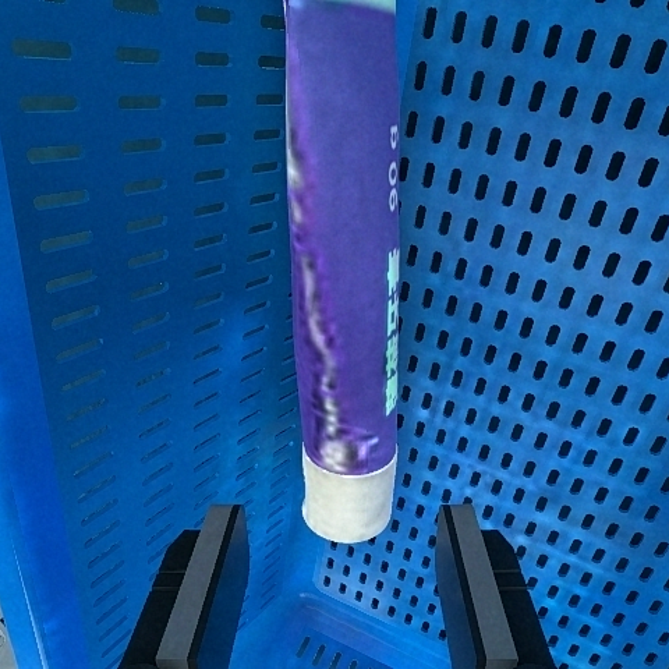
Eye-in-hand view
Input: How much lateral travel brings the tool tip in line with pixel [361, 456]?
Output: right 5 mm
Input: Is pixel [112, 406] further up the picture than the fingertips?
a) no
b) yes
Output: b)
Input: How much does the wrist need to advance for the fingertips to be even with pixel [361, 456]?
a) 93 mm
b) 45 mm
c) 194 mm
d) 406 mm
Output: b)
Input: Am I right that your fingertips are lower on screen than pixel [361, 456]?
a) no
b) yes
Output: b)
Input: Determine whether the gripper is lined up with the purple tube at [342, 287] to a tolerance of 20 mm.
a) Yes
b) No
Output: b)
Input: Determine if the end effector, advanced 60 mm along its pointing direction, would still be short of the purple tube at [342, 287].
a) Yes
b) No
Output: b)
